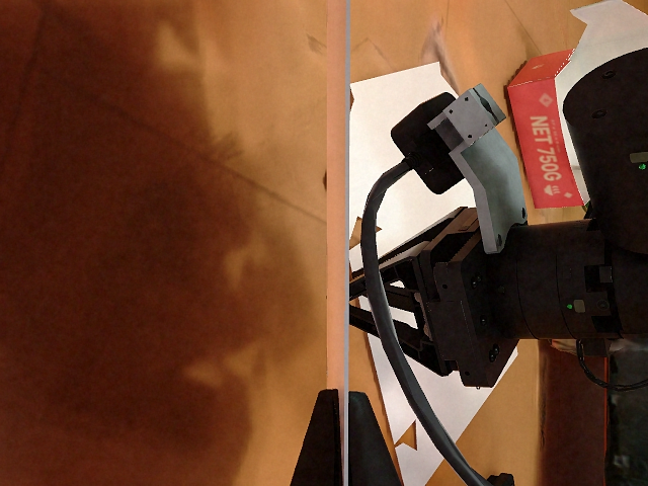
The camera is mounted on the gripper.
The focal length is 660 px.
Prompt: Give an estimate of the distance between the point at x=223, y=142 and the point at x=279, y=275. I need it in cm. No need to be exact.
Response: 10 cm

Prompt: Distance of the point at x=223, y=142 from the lens? I need it in cm. No need to be exact.
Response: 41 cm

Prompt: Could you check if the point at x=279, y=275 is closer to the camera than 60 cm?
Response: Yes

Prompt: Can you measure the point at x=355, y=96 to the point at x=363, y=369? I need it in cm. No need to be exact.
Response: 22 cm

Prompt: Depth estimate for the point at x=422, y=163, please. I need it in cm. No need to be exact.
Response: 30 cm

Prompt: I want to know how far the point at x=225, y=443 is from the camera. I need it in cm. No need to be exact.
Response: 40 cm

